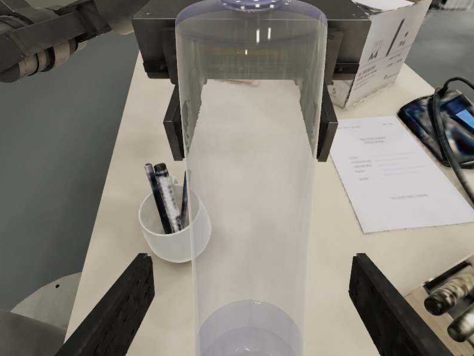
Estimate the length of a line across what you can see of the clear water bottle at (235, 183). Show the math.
Actual span ≈ 5.4 cm
Opposite edges: (186, 183), (314, 183)
Span in pixels = 314 − 186 = 128 px
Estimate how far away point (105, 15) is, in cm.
34.7
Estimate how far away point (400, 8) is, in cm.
51.7
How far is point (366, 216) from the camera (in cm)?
44.3
